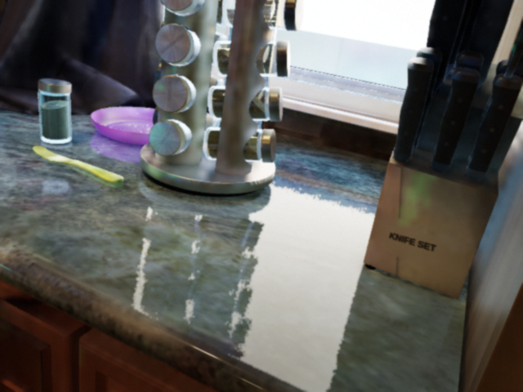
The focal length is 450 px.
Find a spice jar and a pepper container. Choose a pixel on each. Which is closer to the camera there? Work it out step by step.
Spice jar: pixel (270, 102), depth: about 56.2 cm
Pepper container: pixel (53, 129), depth: about 67.6 cm
Comparison: 56.2 < 67.6
Closer to the camera: spice jar
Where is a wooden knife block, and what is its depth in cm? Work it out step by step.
Location: (438, 213)
Edge pixels: (398, 129), (506, 154)
Size in pixels = sqrt((506 - 398)^2 + (154 - 129)^2) = 111 px
Physical size: about 10.2 cm
Depth = focal length * physical size / size in pixels = 450 * 10.2 / 111 = 41.4 cm
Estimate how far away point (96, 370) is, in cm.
41.3
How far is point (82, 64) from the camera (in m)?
0.93
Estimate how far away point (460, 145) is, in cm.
42.4
